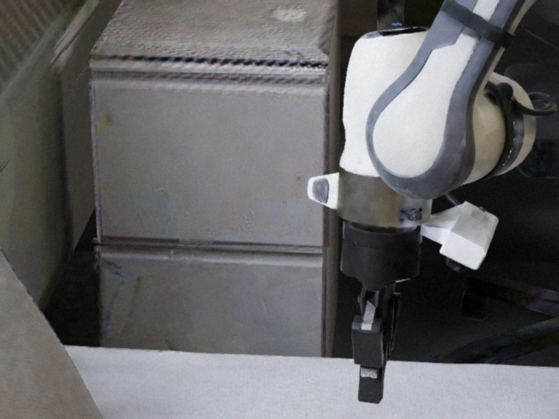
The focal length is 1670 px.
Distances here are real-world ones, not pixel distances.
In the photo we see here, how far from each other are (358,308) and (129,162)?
119.8cm

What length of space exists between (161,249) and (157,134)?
21.4 cm

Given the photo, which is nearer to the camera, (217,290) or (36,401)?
(36,401)

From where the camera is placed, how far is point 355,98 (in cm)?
151.6

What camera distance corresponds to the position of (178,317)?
9.261ft

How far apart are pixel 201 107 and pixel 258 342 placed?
42.9 centimetres

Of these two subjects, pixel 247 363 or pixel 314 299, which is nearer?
pixel 247 363

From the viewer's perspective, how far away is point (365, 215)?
1527 millimetres

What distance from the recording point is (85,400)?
174.9 centimetres

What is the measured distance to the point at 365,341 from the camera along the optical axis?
1.538 meters

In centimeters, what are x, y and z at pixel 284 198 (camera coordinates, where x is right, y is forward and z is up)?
(0.8, 271.8, 1.8)

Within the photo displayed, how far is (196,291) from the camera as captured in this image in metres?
2.799

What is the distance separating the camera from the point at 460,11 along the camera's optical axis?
1.367 m

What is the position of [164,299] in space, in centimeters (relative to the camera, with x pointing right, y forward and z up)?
(-19.4, 281.1, -15.1)

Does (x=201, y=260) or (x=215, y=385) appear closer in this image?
(x=215, y=385)

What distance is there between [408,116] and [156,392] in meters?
0.674

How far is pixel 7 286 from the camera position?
66.67 inches

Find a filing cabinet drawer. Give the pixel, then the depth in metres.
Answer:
(180, 129), 2.686 metres
